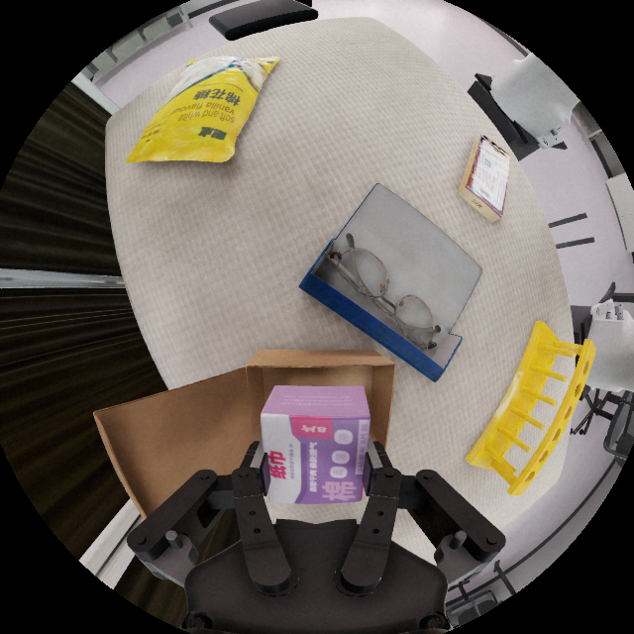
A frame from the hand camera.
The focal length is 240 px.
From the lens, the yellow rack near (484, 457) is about 0.224 meters away.
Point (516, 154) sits 0.276 meters from the camera.
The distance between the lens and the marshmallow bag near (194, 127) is 0.173 meters.
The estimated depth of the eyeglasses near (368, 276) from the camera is 0.202 meters.
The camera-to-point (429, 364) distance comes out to 0.195 meters.
